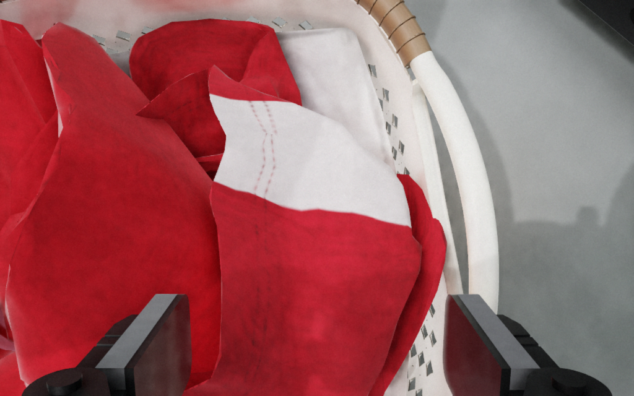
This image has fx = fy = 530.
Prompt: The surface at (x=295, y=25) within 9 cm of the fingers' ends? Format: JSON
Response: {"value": false}

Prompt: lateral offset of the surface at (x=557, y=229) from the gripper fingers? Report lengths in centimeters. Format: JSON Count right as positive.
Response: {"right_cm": 14.0}

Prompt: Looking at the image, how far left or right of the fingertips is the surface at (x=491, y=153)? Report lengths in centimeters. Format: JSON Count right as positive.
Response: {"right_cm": 10.5}

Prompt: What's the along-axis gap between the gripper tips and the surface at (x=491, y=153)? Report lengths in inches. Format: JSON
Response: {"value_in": 7.8}

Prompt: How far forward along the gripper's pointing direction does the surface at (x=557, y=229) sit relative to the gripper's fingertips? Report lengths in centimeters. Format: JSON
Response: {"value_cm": 17.9}

